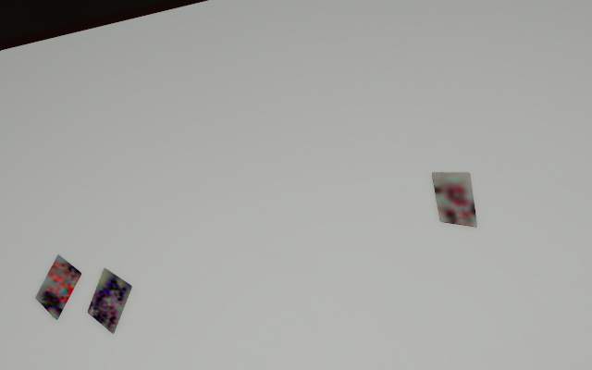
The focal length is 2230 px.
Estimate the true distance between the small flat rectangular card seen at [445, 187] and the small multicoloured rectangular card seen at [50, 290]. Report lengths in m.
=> 0.51
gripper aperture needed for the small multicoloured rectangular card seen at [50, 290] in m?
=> 0.03
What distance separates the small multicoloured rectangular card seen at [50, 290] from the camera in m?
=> 2.36
